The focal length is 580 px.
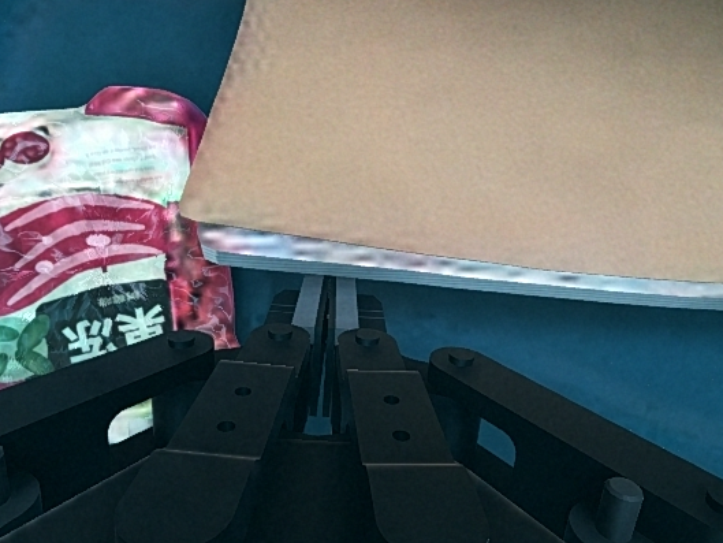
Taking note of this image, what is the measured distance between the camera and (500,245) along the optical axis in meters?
0.158

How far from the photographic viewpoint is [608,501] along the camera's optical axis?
0.080 metres

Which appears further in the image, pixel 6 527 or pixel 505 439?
pixel 505 439

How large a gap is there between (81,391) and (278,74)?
0.395 feet

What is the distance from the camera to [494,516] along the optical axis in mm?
74

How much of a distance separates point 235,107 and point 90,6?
0.320 ft

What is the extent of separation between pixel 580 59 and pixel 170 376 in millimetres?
169

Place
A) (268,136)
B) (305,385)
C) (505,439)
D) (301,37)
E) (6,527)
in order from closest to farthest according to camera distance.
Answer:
(6,527)
(305,385)
(268,136)
(301,37)
(505,439)

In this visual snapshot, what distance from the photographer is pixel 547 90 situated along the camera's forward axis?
18.9 cm

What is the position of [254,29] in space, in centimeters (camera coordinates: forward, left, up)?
(19.1, 3.5, 7.9)

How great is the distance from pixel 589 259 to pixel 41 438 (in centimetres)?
13.6

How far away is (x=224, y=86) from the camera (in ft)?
0.571

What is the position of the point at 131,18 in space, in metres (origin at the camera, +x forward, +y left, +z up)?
(0.220, 0.087, 0.095)

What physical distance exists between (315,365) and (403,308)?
93 mm

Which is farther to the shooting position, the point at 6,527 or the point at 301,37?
the point at 301,37

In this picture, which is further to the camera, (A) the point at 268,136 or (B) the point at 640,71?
(B) the point at 640,71

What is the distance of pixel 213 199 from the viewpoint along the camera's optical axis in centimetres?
14.9

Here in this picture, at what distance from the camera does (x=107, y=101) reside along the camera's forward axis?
19.3 cm

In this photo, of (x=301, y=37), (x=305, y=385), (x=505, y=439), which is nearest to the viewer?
(x=305, y=385)

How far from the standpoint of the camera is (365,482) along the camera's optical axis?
0.068 m

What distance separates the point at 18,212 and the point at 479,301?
0.523 ft

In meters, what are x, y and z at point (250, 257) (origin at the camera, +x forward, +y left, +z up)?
(0.145, 0.027, 0.003)

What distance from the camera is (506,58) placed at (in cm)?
19.4
